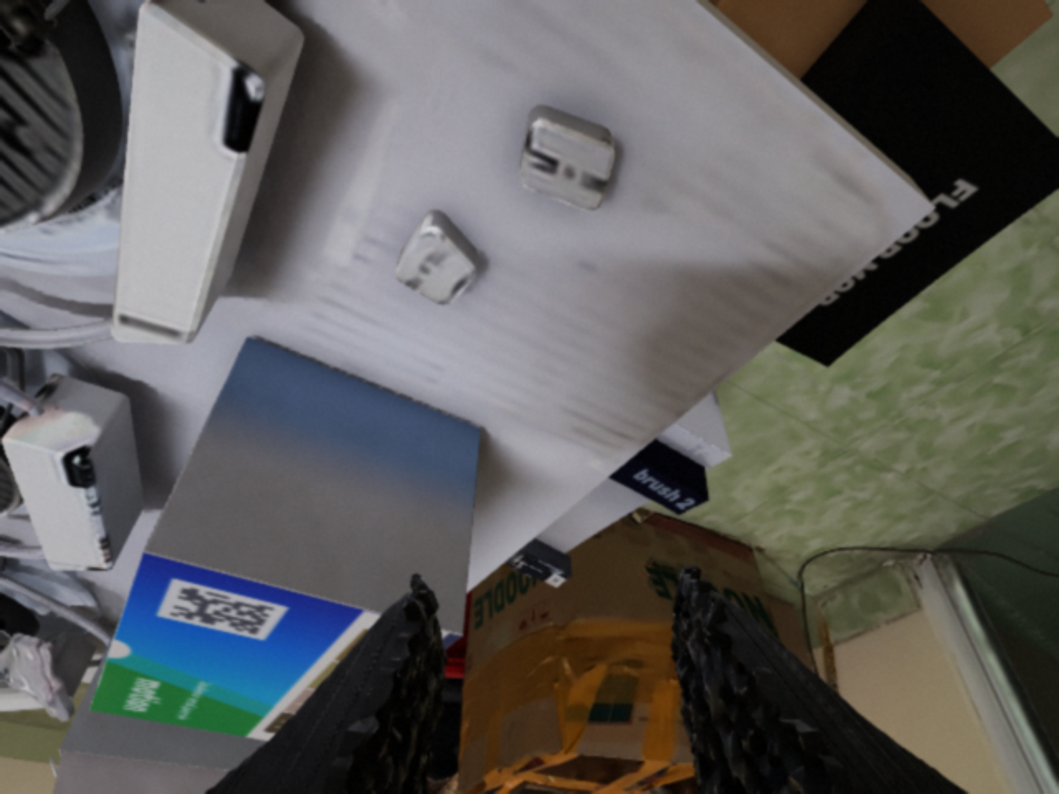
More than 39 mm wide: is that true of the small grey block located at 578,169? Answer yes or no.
No.
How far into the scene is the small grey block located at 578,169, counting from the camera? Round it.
Around 14 cm.
